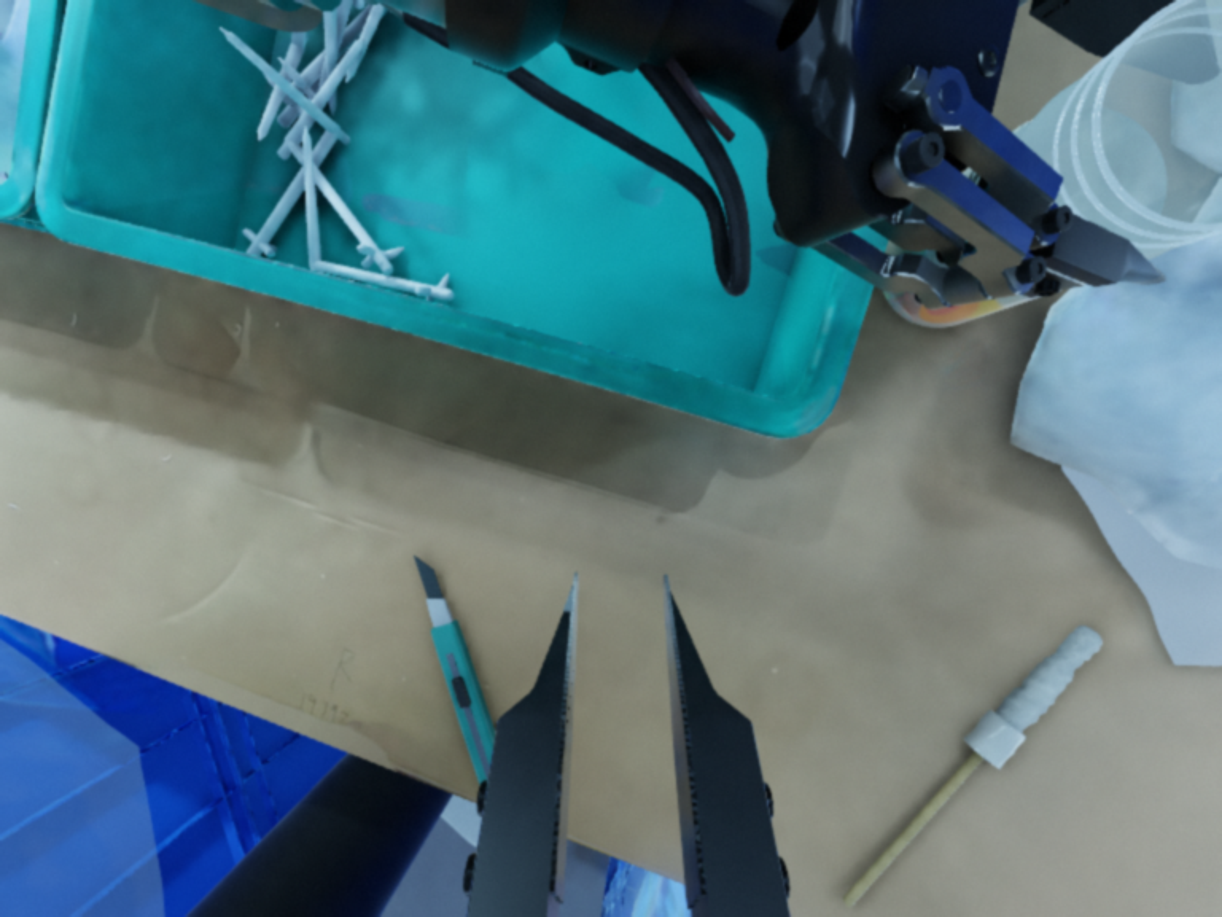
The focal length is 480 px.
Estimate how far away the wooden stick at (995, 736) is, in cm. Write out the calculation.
Actual size ≈ 18.3 cm
Endpoints: (850, 907), (1089, 627)
Apparent size = √((1089 - 850)² + (907 - 627)²) = 368 px
Depth = focal length · actual size / apparent size = 480 · 18.3 / 368 = 23.9 cm
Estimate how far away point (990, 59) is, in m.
0.100
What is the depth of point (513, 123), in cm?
25.4
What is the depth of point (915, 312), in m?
0.223
